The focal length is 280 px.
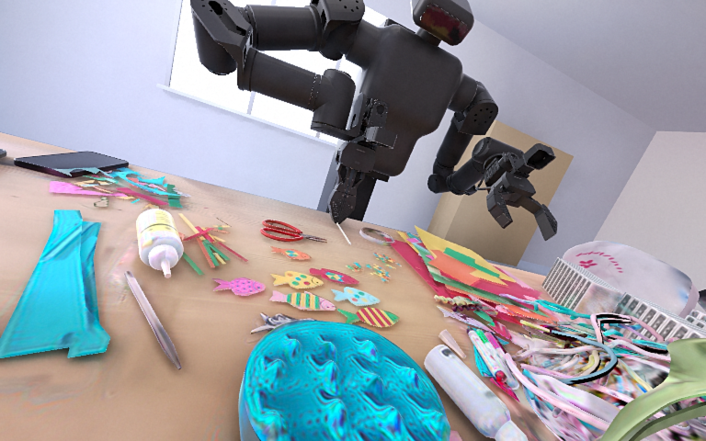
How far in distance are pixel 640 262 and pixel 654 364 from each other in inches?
20.56

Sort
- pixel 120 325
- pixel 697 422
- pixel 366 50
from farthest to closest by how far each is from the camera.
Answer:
pixel 366 50, pixel 697 422, pixel 120 325

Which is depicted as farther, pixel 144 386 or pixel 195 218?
pixel 195 218

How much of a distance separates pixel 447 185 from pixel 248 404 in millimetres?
950

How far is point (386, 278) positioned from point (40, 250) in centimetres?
41.5

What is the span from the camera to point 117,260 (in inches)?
11.49

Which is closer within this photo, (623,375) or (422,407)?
(422,407)

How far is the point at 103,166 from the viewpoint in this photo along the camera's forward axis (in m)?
0.505

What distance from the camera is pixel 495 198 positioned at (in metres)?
0.621

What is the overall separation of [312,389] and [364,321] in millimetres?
148

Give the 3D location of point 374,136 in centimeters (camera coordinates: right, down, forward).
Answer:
(4.1, -15.9, 53.0)

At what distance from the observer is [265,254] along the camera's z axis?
16.27 inches

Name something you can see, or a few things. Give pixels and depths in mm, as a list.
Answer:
- white glue bottle (447, 367): 260 mm
- turquoise strips (52, 286): 229 mm
- light blue fish (353, 293): 381 mm
- black mobile gadget (50, 163): 442 mm
- striped pink fish cutout (306, 299): 332 mm

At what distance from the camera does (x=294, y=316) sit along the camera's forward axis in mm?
299

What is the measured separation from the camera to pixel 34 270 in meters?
0.239

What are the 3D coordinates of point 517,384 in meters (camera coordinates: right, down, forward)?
(0.175, 0.175, 0.299)

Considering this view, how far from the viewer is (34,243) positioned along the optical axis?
27.5 cm

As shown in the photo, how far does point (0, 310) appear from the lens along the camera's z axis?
200 mm
